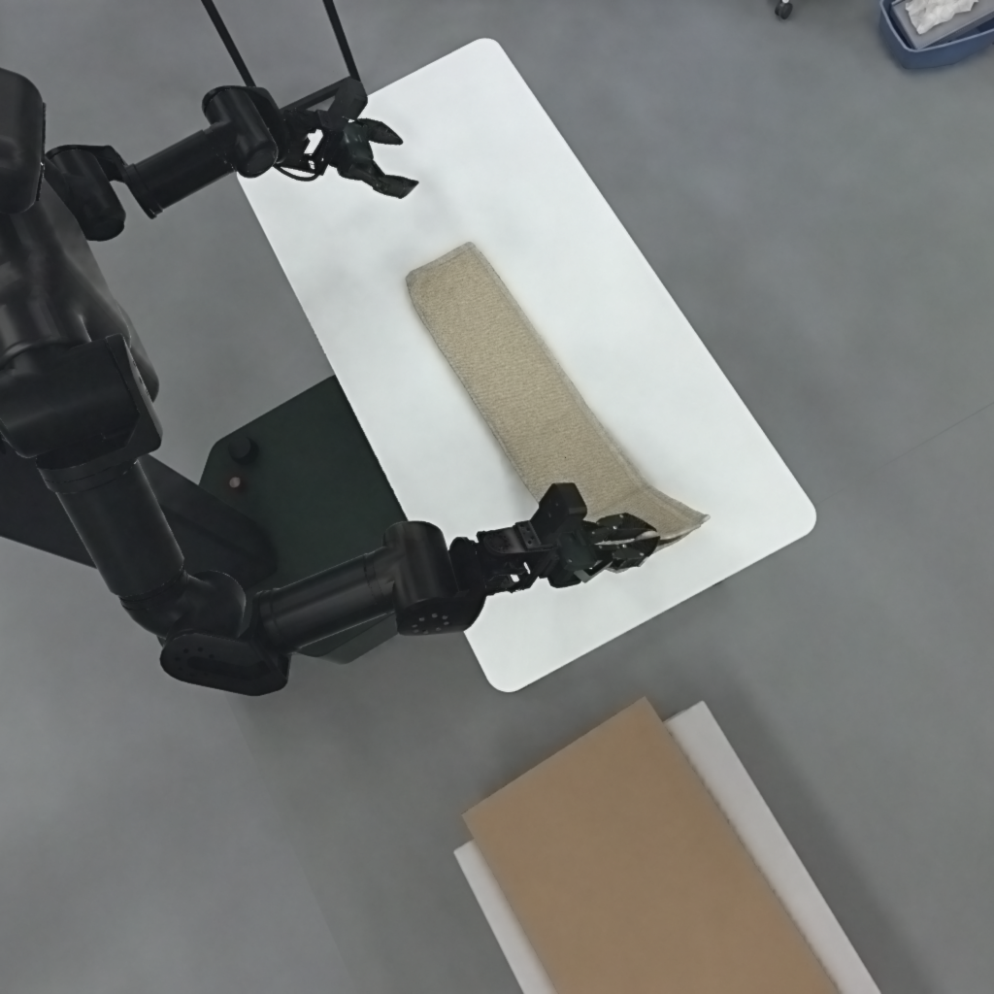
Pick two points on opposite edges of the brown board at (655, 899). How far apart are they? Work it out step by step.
True span ≈ 43.6 cm
Endpoints: (545, 971), (741, 844)
Apparent span = sqrt((741 - 545)^2 + (971 - 844)^2) = 234 px
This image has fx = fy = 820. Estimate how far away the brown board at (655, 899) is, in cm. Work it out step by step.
Depth = focal length * true span / apparent span = 820 * 43.6 / 234 = 152.8 cm
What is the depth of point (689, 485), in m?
1.36
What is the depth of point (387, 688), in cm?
211.2
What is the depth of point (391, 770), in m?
2.05
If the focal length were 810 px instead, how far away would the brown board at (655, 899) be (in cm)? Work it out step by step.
Depth = focal length * true span / apparent span = 810 * 43.6 / 234 = 150.9 cm
